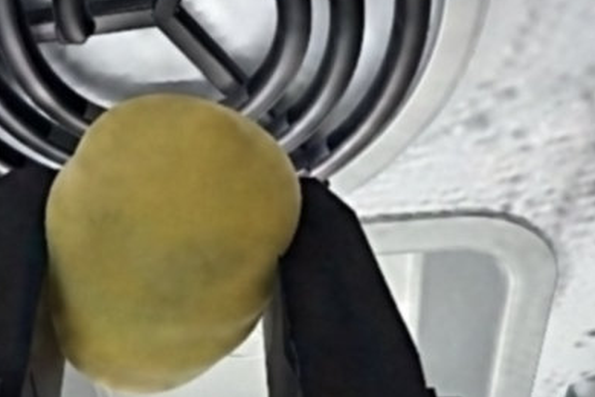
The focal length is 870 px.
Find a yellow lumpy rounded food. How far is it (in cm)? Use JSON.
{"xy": [176, 275], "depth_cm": 10.3}
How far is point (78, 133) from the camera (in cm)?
17.9
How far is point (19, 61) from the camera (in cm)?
16.7
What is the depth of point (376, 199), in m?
0.217
